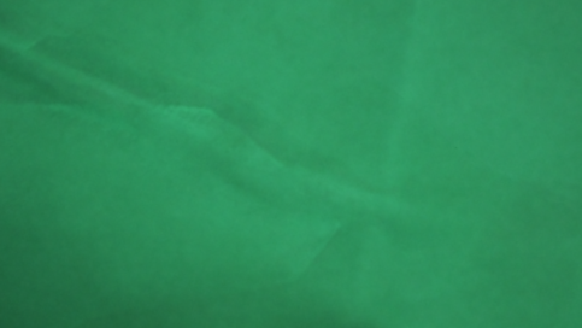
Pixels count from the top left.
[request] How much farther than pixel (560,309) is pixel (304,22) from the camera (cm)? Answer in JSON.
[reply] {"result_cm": 4.5}
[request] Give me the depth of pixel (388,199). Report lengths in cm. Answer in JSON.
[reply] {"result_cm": 25.4}
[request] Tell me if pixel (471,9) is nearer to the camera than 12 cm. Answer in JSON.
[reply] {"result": false}
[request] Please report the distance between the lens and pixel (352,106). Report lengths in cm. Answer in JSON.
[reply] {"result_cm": 27.1}
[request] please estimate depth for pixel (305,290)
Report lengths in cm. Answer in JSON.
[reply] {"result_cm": 24.8}
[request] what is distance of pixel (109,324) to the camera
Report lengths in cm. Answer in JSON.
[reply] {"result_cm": 24.6}
